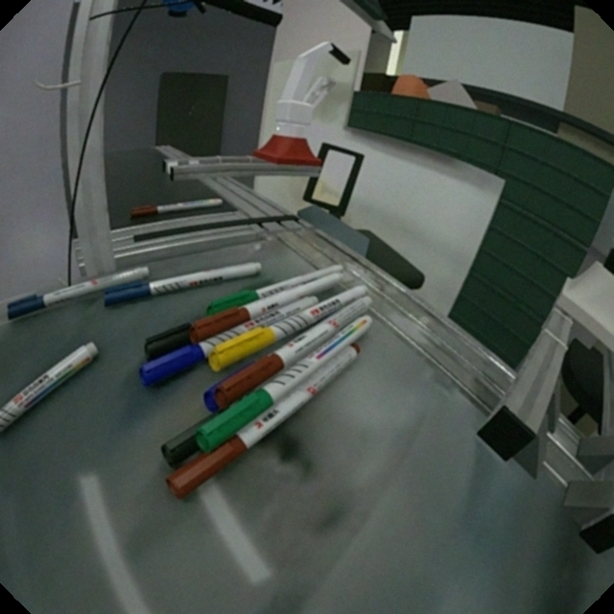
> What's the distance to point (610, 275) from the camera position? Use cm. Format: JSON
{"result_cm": 21.1}
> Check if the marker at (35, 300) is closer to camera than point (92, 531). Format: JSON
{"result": false}
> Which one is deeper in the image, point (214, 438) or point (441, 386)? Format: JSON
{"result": "point (441, 386)"}
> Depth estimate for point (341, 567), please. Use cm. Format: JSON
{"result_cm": 8.4}
